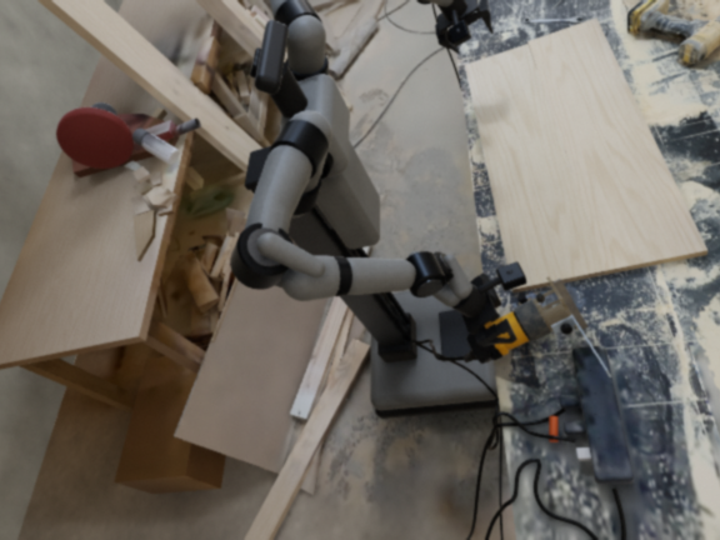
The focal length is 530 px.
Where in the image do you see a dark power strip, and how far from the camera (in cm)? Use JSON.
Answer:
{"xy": [603, 401], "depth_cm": 95.1}

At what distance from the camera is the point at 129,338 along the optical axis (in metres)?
1.62

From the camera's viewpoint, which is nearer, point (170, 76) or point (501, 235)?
point (501, 235)

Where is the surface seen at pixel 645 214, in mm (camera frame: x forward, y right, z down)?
(1131, 603, -118)

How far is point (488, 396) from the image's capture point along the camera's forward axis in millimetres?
1812

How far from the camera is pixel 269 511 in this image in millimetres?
2005

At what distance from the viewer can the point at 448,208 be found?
249.9 cm

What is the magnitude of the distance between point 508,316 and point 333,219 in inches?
17.87

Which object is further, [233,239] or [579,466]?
[233,239]

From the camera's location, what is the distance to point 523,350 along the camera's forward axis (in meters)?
1.09

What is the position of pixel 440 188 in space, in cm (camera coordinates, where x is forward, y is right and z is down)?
(258.1, 39.2, -40.0)

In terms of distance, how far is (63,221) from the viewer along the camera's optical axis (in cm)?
210.6

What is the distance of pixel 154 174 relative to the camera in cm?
200.8

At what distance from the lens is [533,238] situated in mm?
1199

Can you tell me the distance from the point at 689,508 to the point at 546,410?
258 millimetres

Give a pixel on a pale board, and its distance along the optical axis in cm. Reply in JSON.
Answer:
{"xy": [558, 250], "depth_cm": 116.1}

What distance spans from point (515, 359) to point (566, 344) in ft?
0.34

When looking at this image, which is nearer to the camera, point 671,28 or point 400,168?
point 671,28

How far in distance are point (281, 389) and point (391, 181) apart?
1.20 m
